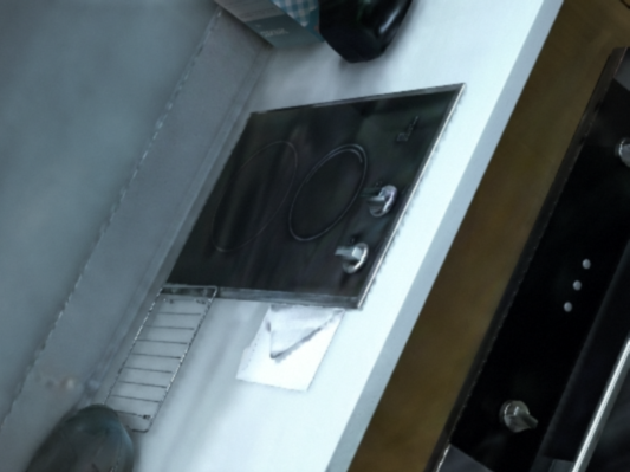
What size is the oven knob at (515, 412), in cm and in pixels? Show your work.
Actual span ≈ 4.0 cm
Opposite edges: (511, 399), (521, 431)
Span in the image = √((521 - 511)² + (431 - 399)²) = 34 px
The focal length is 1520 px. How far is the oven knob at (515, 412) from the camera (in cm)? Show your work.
Depth = focal length · actual span / span in the image = 1520 · 4.0 / 34 = 178.8 cm
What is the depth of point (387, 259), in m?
1.790
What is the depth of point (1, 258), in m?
2.146
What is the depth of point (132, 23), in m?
2.252
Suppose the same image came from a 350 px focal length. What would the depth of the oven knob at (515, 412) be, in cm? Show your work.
Depth = focal length · actual span / span in the image = 350 · 4.0 / 34 = 41.2 cm
